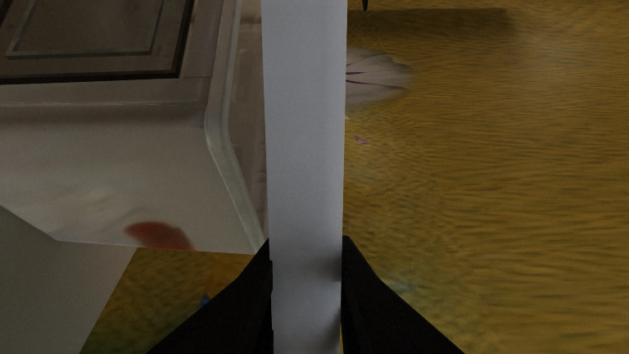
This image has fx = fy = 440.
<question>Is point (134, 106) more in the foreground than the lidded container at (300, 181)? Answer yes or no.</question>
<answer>No.</answer>
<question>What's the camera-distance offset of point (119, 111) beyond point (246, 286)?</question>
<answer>0.201 m.</answer>
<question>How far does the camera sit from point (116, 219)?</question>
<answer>0.472 m.</answer>
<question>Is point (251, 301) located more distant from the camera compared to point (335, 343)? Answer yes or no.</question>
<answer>No.</answer>
